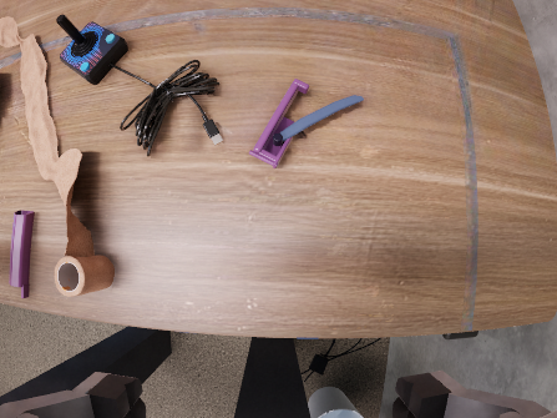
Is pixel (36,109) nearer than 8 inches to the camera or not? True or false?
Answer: False.
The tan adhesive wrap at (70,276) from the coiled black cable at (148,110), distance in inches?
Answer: 9.4 inches.
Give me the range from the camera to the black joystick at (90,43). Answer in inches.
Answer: 14.9 inches.
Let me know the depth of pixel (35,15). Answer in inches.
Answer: 17.0 inches.
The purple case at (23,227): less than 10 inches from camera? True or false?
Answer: False.
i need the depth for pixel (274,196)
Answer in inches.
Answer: 15.4 inches.
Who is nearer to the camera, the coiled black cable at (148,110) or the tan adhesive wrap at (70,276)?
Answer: The tan adhesive wrap.
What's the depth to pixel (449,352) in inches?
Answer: 28.9 inches.
